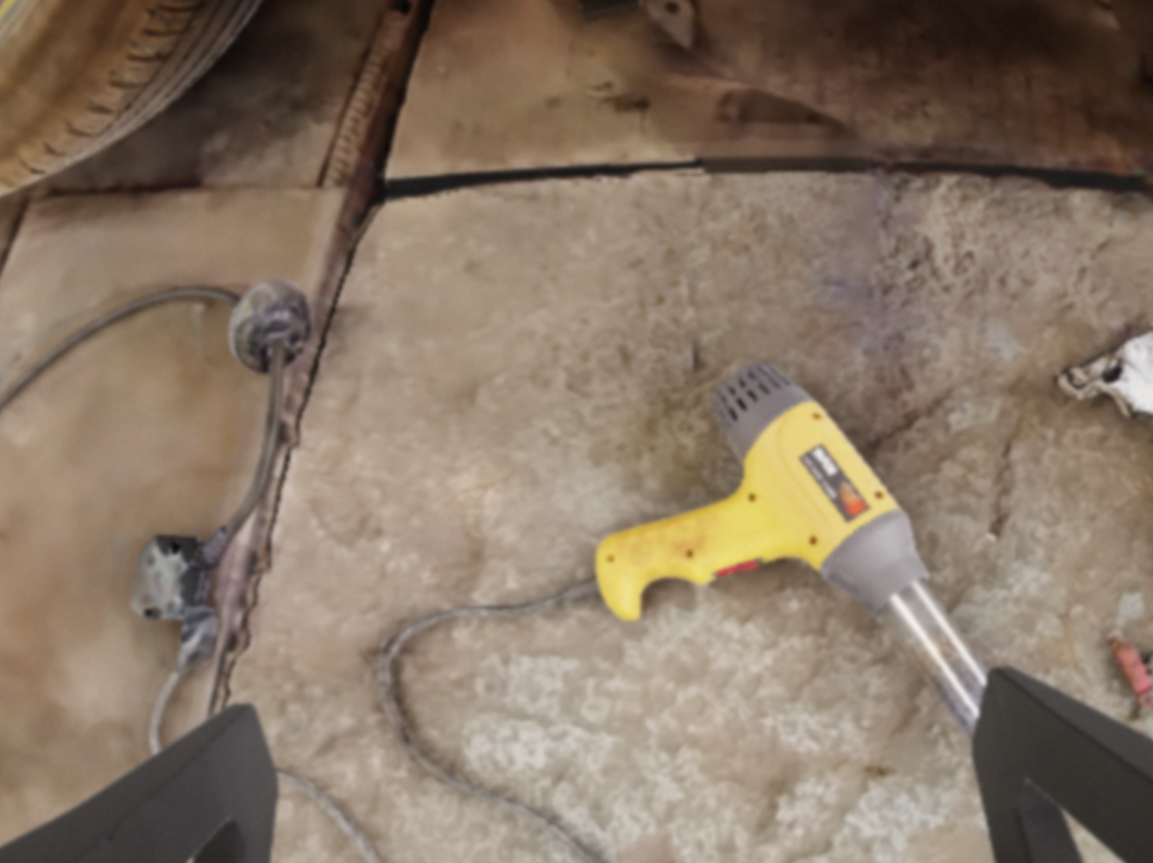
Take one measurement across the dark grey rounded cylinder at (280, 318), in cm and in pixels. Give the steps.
Physical span ≈ 6.5 cm
Endpoints: (238, 361), (304, 295)
Span in pixels = √((304 − 238)² + (361 − 295)²) = 93 px
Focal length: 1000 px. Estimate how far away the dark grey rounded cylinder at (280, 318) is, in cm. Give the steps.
Distance from the camera = focal length × physical span ÷ span in pixels = 1000 × 6.5 ÷ 93 = 69.9 cm
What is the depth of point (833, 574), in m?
0.542
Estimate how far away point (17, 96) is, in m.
0.620
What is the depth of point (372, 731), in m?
0.634
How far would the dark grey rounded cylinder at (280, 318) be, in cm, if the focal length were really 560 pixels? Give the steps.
Distance from the camera = focal length × physical span ÷ span in pixels = 560 × 6.5 ÷ 93 = 39.1 cm
